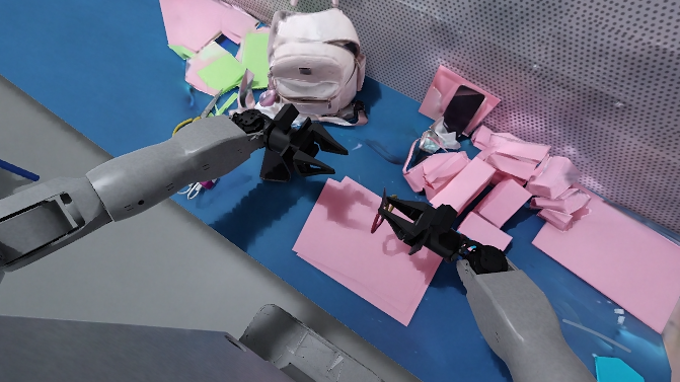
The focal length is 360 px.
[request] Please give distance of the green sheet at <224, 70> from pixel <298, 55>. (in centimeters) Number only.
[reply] 36.9
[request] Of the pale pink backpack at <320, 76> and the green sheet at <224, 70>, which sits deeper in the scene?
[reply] green sheet
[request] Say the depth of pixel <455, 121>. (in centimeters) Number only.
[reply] 95.6
